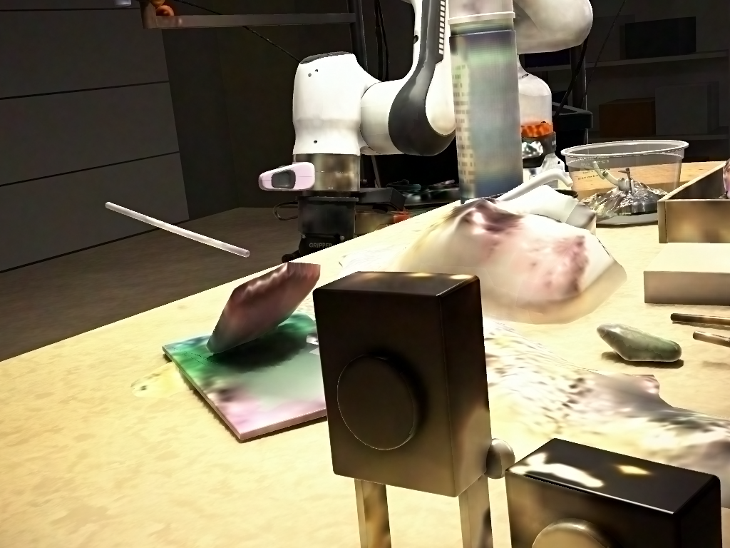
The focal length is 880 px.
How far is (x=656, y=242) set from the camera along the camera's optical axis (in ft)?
2.458

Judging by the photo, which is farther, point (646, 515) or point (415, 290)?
point (415, 290)

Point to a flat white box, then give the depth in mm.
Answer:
(676, 268), 566 mm

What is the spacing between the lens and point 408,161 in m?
1.822

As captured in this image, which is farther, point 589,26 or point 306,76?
point 589,26

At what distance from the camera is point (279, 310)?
511mm

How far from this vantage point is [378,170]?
6.059 ft

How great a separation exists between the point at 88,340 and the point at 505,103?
482 millimetres

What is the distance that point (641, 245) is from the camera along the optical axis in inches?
29.20

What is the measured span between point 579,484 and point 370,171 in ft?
6.516

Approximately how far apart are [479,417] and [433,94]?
895 mm

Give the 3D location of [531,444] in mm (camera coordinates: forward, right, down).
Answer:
(368, 70, 71)

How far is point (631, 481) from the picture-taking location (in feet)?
0.613

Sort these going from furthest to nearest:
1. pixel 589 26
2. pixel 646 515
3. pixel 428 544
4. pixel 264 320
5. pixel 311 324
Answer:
pixel 589 26
pixel 311 324
pixel 264 320
pixel 428 544
pixel 646 515

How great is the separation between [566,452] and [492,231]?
0.363m

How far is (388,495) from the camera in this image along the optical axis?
13.67 inches

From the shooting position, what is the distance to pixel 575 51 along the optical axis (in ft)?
6.906

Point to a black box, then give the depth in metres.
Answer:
[424,376], 0.226 metres

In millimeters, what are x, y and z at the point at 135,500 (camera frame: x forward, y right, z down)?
(364, -95, 94)
